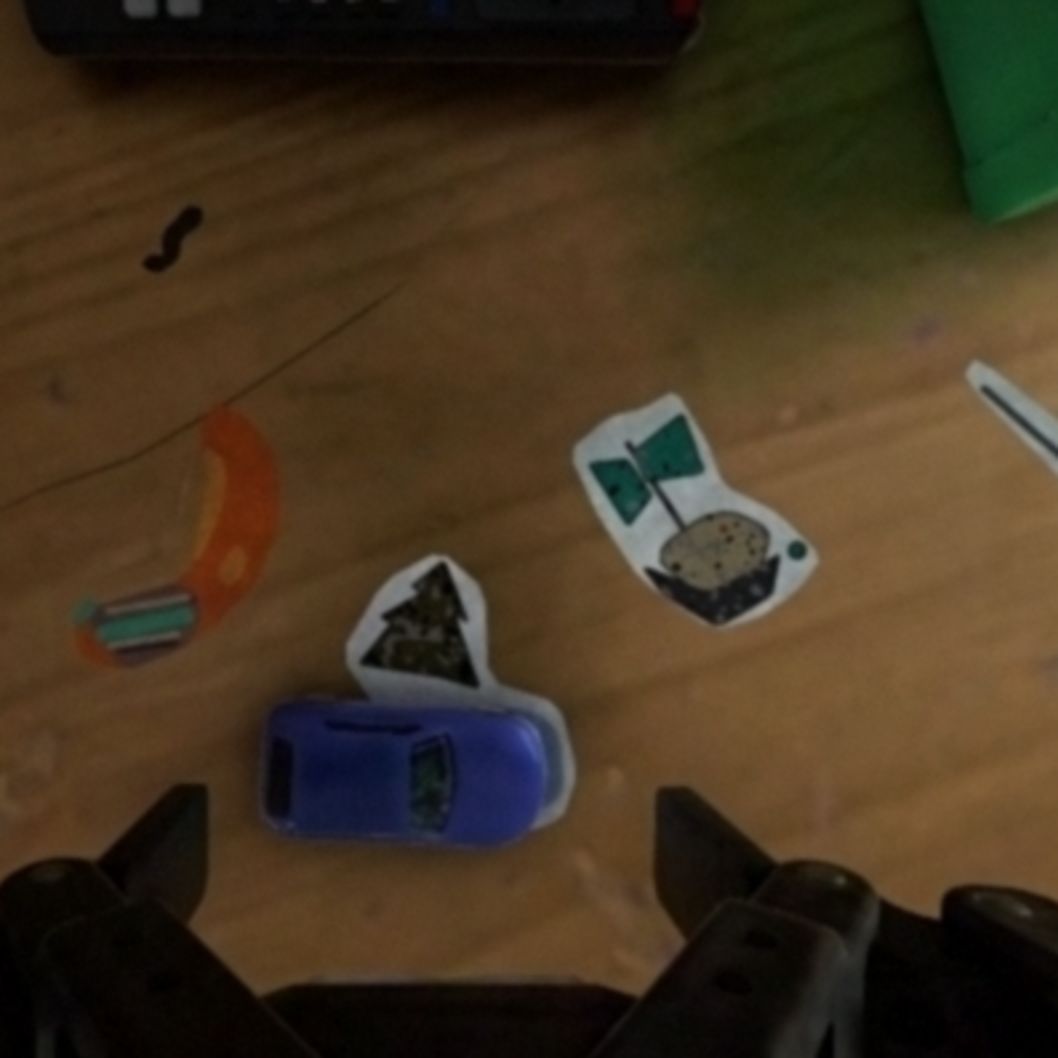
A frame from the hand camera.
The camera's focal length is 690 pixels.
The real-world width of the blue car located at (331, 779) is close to 3 centimetres.
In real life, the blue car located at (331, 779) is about 7 centimetres long.
